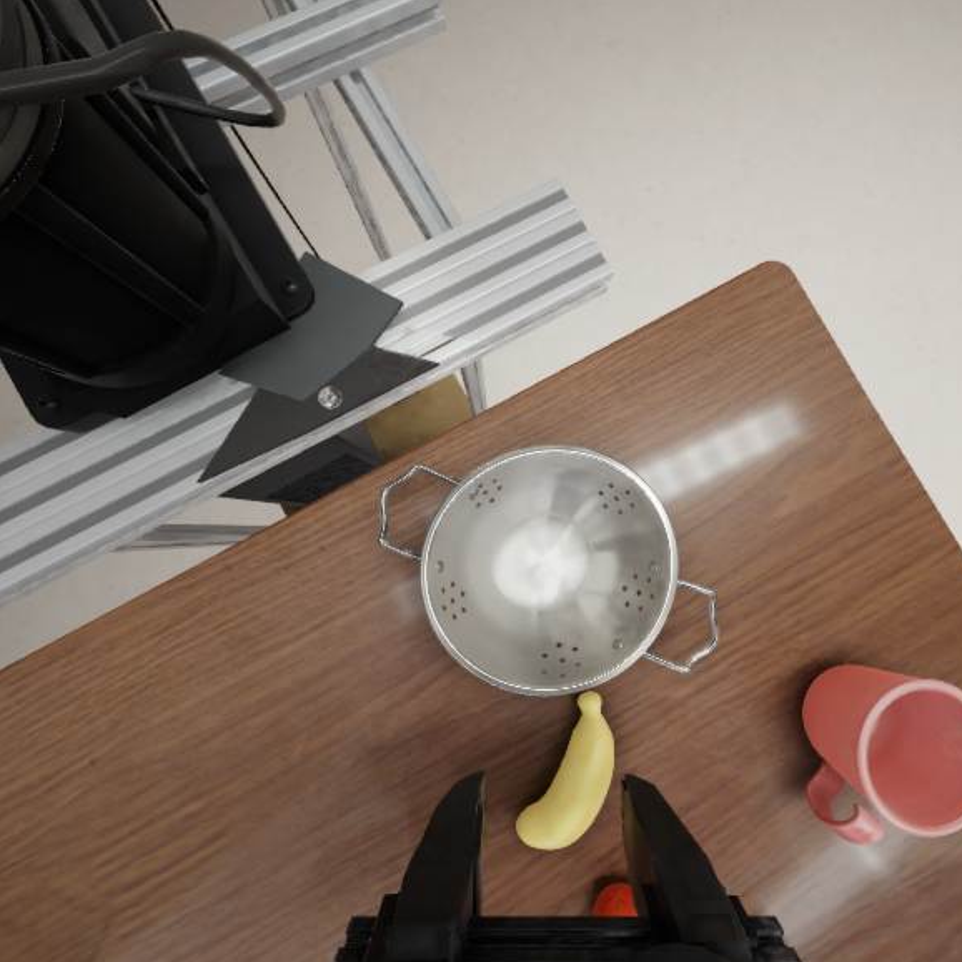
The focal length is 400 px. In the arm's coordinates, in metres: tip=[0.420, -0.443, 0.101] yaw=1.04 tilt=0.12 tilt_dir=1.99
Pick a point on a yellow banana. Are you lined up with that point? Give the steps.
Yellow banana: at (581, 773)
Where the gripper would land: (538, 720)
Offset right in the image ≈ 0.017 m
Offset up in the image ≈ -0.015 m
Image right, in the arm's axes = (cos(yaw), sin(yaw)) = (cos(1.04), sin(1.04)) = (0.506, 0.862)
Image up, in the arm's axes = (-sin(yaw), cos(yaw)) = (-0.862, 0.506)
Move = offset right · image right + offset up · image up = 0.017 · (0.506, 0.862) + (-0.015) · (-0.862, 0.506) = (0.022, 0.007) m
Goal = tip + move = (0.420, -0.443) + (0.022, 0.007) = (0.442, -0.436) m
Distance to move = √(0.022² + 0.007²) = 0.023 m
Lined up (within 0.02 m)? 0.023 ≥ 0.02, so no
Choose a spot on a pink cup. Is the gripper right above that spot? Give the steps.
Pink cup: at (901, 733)
Where the gripper would land: (538, 720)
Offset right in the image ≈ 0.174 m
Offset up in the image ≈ -0.007 m
Image right, in the arm's axes = (cos(yaw), sin(yaw)) = (cos(1.04), sin(1.04)) = (0.506, 0.862)
Image up, in the arm's axes = (-sin(yaw), cos(yaw)) = (-0.862, 0.506)
Move = offset right · image right + offset up · image up = 0.174 · (0.506, 0.862) + (-0.007) · (-0.862, 0.506) = (0.094, 0.146) m
Goal = tip + move = (0.420, -0.443) + (0.094, 0.146) = (0.514, -0.297) m
Distance to move = √(0.094² + 0.146²) = 0.174 m
Lined up (within 0.02 m)? 0.174 ≥ 0.02, so no
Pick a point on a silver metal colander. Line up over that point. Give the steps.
Silver metal colander: at (518, 588)
Where the gripper would land: (538, 720)
Offset right in the image ≈ -0.010 m
Offset up in the image ≈ 0.063 m
Image right, in the arm's axes = (cos(yaw), sin(yaw)) = (cos(1.04), sin(1.04)) = (0.506, 0.862)
Image up, in the arm's axes = (-sin(yaw), cos(yaw)) = (-0.862, 0.506)
Move = offset right · image right + offset up · image up = -0.010 · (0.506, 0.862) + 0.063 · (-0.862, 0.506) = (-0.059, 0.023) m
Goal = tip + move = (0.420, -0.443) + (-0.059, 0.023) = (0.361, -0.420) m
Distance to move = √((-0.059)² + 0.023²) = 0.063 m
Lined up to begin with (within 0.02 m)? 0.063 ≥ 0.02, so no
